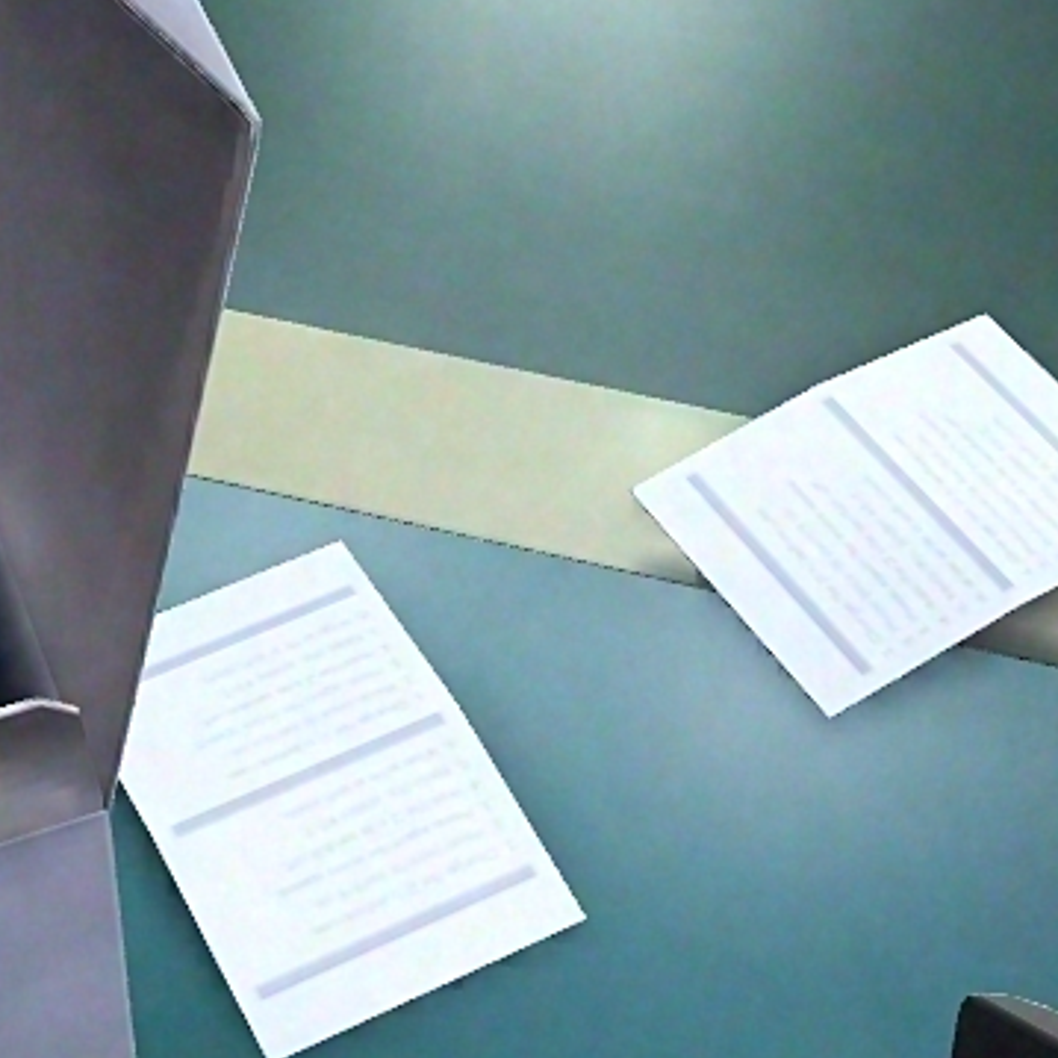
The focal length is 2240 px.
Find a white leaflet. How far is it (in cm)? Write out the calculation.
Position in the image: (319, 829)
Edges: (171, 872), (465, 717)
Apparent span = sqrt((465 - 171)**2 + (872 - 717)**2) = 332 px
Actual span ~ 5.7 cm
Distance from the camera = focal length * actual span / apparent span = 2240 * 5.7 / 332 = 38.5 cm
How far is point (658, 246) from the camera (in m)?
0.45
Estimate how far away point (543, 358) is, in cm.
43.0
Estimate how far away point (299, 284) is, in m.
0.44
